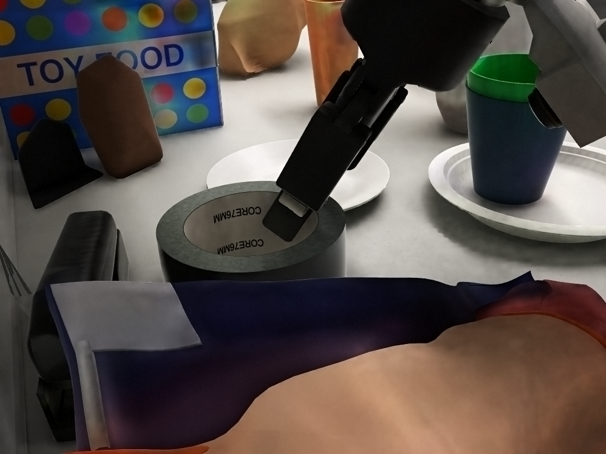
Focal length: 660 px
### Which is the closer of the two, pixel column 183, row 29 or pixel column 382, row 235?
pixel column 382, row 235

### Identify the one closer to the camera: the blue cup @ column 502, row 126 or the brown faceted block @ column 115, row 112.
blue cup

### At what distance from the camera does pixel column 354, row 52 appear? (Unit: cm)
66.3

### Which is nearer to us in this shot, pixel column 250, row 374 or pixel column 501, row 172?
pixel column 250, row 374

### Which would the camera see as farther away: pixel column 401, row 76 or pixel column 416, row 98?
pixel column 416, row 98

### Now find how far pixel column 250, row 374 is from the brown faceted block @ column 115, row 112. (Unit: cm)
37.9

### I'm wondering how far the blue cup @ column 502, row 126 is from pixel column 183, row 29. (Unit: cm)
31.2

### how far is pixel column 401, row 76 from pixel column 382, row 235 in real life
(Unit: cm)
16.3

